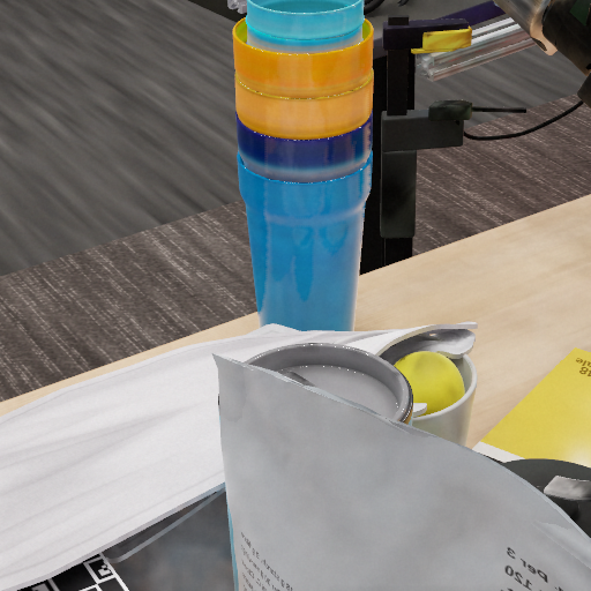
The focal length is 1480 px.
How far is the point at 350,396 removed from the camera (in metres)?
0.68

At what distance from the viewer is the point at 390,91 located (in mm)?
1393

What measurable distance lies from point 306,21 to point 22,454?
30.9cm

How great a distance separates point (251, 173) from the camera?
3.082 ft

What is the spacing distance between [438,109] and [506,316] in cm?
36.8

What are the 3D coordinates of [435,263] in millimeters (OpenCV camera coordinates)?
(107, -24, 1135)

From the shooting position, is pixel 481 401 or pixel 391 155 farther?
pixel 391 155

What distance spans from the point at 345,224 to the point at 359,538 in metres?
0.46

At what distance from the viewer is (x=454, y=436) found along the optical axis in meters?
0.78

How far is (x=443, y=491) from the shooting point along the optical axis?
1.560 ft

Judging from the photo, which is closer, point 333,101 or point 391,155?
point 333,101

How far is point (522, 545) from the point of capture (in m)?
0.45

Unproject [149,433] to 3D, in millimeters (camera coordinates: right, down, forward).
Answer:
(-75, 71, 759)

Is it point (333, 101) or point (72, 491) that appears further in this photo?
point (333, 101)

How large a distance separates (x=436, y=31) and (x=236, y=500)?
2.787ft

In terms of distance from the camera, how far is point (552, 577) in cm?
44.7

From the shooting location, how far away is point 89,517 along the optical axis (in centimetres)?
69.7
